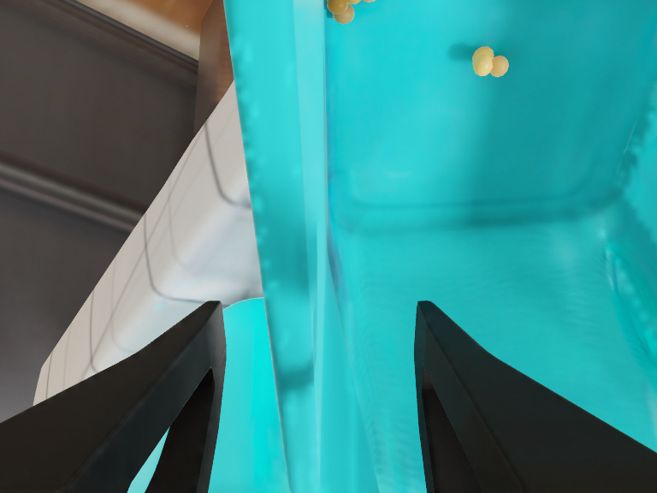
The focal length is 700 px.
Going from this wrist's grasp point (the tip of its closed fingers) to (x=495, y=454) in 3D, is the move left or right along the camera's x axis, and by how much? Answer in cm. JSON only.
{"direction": "right", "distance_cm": 2.1}

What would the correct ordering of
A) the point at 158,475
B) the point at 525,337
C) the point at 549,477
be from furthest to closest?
the point at 525,337 → the point at 158,475 → the point at 549,477

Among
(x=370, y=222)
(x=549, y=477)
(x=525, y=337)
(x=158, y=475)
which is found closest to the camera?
(x=549, y=477)

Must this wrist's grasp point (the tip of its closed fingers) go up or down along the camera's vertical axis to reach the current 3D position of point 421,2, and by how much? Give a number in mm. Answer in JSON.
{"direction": "up", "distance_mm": 85}

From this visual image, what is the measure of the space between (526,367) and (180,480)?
0.14 m

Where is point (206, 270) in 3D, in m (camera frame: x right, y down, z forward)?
(-0.047, 0.009, 0.276)

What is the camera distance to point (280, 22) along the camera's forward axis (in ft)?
0.28

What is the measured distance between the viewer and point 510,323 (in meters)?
0.24

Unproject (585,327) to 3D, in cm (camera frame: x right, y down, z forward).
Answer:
(8.7, 2.7, 23.8)

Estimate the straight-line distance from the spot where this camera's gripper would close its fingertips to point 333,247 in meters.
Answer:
0.10

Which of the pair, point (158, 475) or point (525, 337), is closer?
point (158, 475)

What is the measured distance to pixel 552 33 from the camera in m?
0.21

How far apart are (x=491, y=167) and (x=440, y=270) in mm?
41

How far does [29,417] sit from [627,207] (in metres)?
0.22

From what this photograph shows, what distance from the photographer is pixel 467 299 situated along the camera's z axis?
9.64 inches

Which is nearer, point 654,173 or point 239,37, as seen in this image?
point 239,37

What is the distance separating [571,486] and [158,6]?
40.70 inches

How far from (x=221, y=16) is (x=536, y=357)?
808 mm

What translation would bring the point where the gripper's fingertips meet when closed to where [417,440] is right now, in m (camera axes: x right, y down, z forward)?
(0.029, 0.043, 0.068)

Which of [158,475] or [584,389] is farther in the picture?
[584,389]

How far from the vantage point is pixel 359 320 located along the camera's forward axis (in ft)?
0.78

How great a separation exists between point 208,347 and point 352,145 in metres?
0.12

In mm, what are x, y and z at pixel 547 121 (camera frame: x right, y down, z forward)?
(72, -41, 231)

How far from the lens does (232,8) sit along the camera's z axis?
8.5 cm

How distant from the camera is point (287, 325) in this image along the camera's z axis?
0.13 meters

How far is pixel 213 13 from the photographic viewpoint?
3.186 feet

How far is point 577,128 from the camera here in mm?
234
